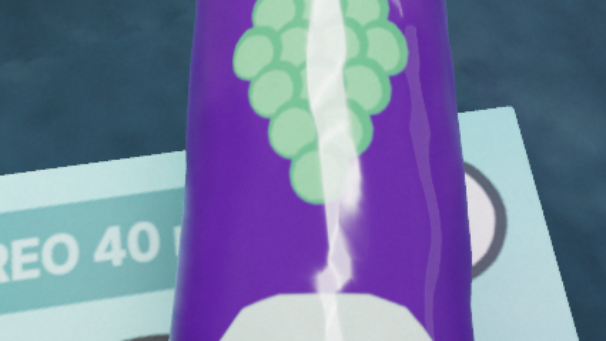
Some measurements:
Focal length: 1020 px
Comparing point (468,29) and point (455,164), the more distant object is point (468,29).
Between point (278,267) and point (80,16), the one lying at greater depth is point (80,16).
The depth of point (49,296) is 8.0 inches.
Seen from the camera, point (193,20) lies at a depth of 14.1 inches.
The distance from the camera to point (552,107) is 13.5 inches.
